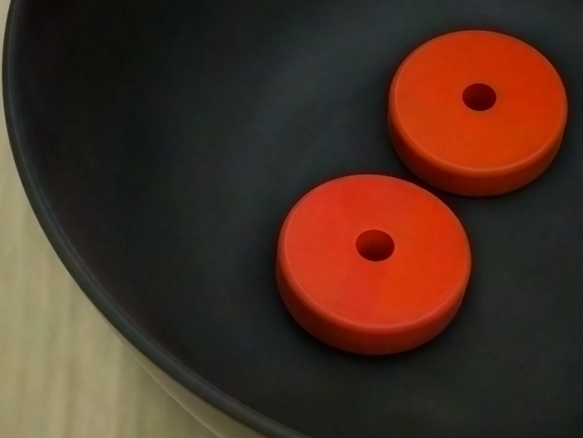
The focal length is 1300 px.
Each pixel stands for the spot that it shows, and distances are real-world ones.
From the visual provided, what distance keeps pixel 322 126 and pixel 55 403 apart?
0.082 m

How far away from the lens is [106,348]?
253 mm

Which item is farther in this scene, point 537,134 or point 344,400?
point 537,134

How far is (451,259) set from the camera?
0.244 metres

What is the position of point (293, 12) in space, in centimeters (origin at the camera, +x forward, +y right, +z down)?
(28.1, 0.1, -4.5)

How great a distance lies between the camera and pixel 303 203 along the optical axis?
0.821 feet

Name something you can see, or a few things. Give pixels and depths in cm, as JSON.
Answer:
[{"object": "red ring", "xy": [356, 314], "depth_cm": 23.6}]

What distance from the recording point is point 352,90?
28.3 centimetres

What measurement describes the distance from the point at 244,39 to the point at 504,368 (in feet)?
0.292

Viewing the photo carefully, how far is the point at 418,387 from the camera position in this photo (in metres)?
0.242

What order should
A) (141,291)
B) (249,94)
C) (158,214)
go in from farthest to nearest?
(249,94), (158,214), (141,291)

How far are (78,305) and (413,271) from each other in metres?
0.068

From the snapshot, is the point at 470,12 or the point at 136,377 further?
the point at 470,12

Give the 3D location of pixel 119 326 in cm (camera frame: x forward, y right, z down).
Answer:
(17.8, -2.4, 1.5)

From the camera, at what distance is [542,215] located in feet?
0.863

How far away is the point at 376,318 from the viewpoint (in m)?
0.235

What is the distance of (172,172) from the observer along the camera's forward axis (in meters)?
0.257

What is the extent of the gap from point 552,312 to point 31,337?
0.102m
